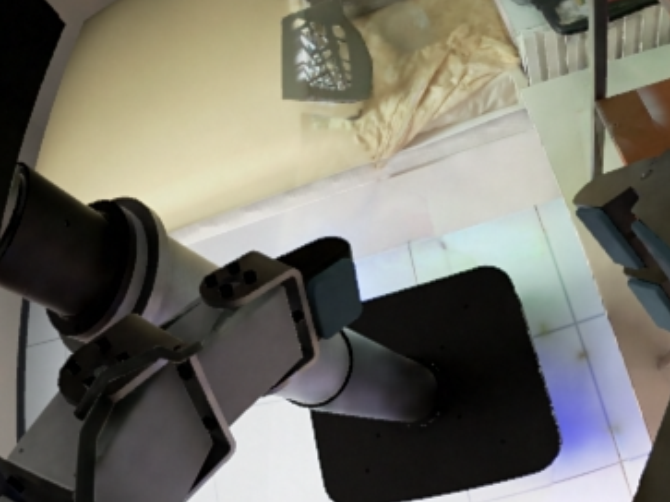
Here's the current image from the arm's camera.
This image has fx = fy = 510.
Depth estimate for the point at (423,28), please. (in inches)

About 51.3 in from the camera.

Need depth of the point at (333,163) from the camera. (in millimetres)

Estimated at 1363 mm.

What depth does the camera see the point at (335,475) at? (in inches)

Close to 51.1 in.

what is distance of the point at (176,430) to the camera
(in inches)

Approximately 4.6 in.

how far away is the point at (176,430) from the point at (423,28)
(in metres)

1.382 m

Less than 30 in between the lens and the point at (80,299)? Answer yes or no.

yes

